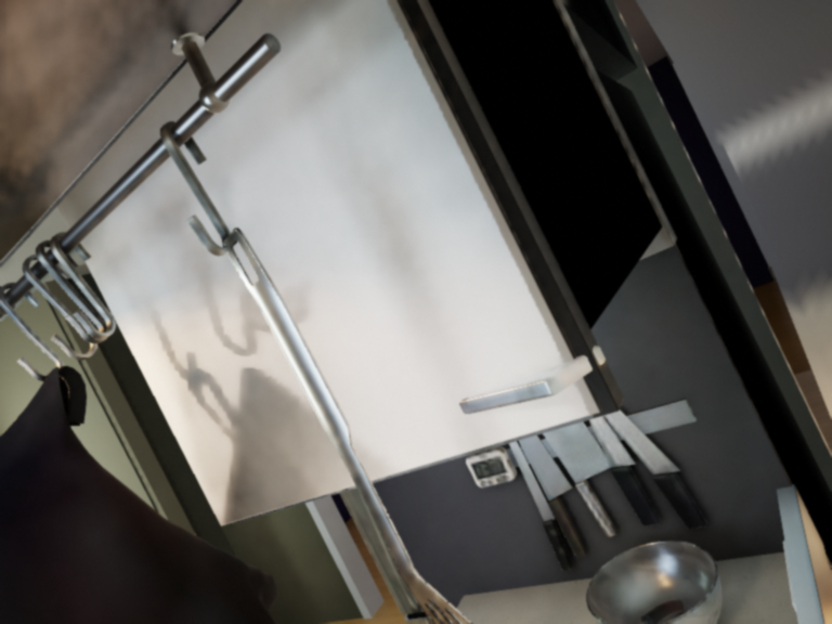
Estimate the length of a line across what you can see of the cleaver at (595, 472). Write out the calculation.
Actual span ≈ 7.6 cm
Edges: (575, 486), (611, 463)
Span in the image = √((611 - 575)² + (486 - 463)²) = 43 px
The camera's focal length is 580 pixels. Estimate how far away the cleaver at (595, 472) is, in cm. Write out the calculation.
Depth = focal length · actual span / span in the image = 580 · 7.6 / 43 = 102.5 cm
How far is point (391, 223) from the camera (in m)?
0.333
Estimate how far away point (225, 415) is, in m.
0.439
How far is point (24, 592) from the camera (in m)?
0.314
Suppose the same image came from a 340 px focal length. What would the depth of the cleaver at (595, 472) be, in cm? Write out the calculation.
Depth = focal length · actual span / span in the image = 340 · 7.6 / 43 = 60.1 cm
